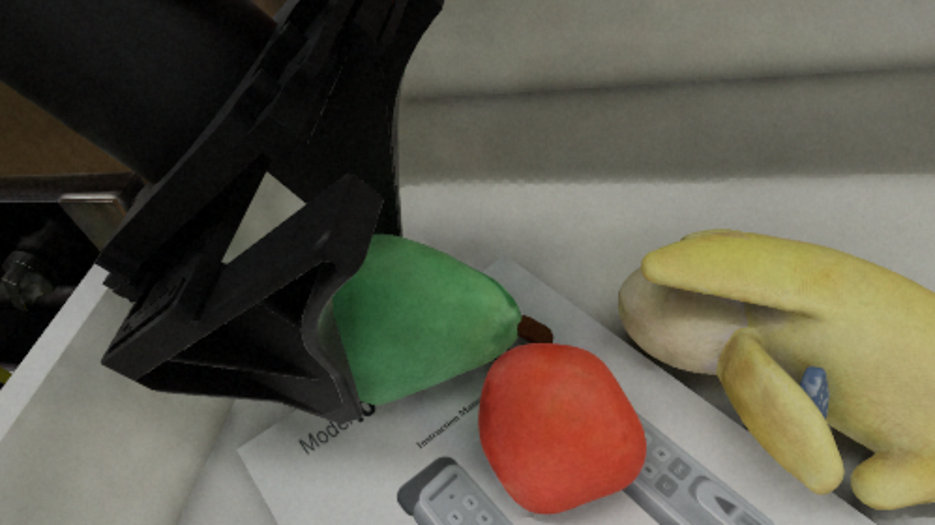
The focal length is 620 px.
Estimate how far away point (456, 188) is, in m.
0.348
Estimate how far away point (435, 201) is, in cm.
34.5
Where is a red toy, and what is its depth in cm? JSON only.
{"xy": [551, 430], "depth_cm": 18.5}
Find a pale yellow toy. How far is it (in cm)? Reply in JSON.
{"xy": [767, 321], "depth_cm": 20.1}
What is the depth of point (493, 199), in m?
0.335
